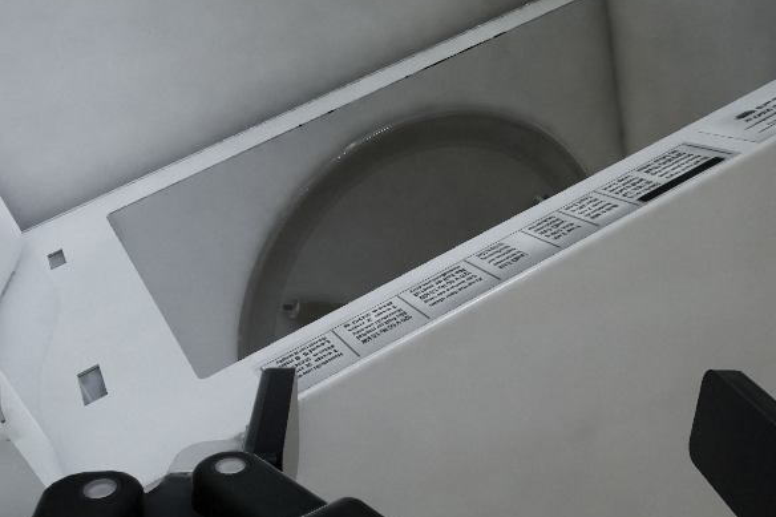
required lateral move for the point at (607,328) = right
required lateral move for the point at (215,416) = left
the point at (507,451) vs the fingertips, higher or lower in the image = lower
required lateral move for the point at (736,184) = right
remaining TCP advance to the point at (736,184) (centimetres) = 8
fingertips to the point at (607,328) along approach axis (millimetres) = 68
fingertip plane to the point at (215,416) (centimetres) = 3
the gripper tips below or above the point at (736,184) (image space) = below
